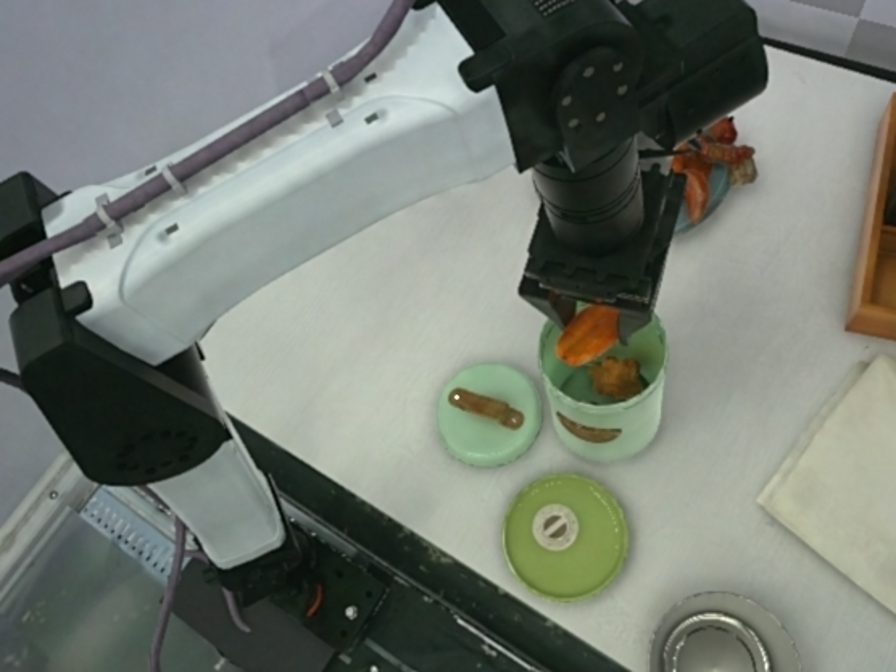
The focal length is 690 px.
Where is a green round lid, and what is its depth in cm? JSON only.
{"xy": [577, 547], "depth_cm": 64.2}
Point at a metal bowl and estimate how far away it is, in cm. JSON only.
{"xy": [756, 655], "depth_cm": 58.6}
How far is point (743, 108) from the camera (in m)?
0.813
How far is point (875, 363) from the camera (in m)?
0.658
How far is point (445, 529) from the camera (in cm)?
67.8
